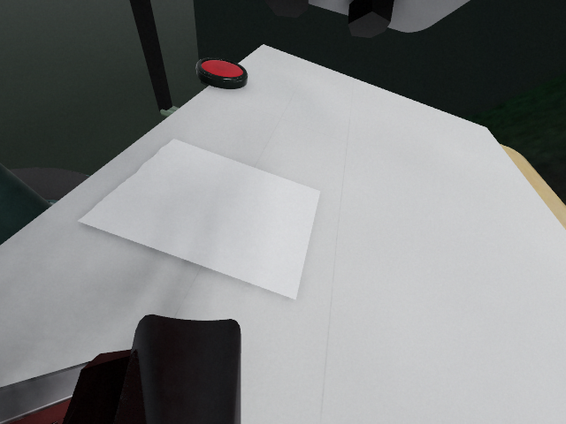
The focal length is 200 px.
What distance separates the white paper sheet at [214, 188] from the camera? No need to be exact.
17 centimeters
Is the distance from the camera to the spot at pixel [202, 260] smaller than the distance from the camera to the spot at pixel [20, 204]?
yes
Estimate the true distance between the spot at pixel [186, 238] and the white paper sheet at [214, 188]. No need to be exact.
5 centimeters
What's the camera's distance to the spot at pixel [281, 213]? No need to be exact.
17 centimeters
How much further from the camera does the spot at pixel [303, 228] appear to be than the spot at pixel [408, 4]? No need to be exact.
15 centimeters
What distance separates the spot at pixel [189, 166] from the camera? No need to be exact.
18 centimeters
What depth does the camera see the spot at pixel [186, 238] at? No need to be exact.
14 centimeters
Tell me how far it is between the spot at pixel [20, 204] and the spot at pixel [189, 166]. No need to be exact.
51 centimeters
